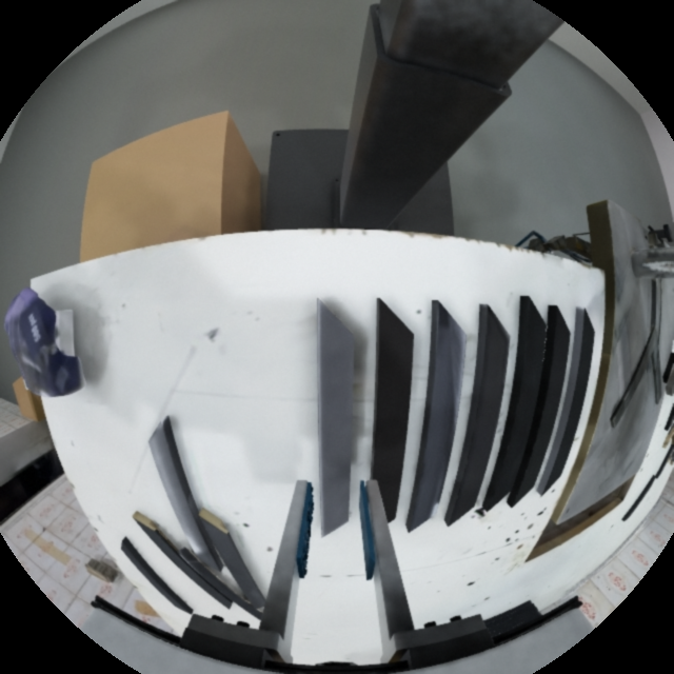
the spot at pixel 63,284 distance to camera - 142 millimetres
the spot at pixel 396,138 range from camera - 266 millimetres
range to the spot at pixel 358,304 - 149 millimetres
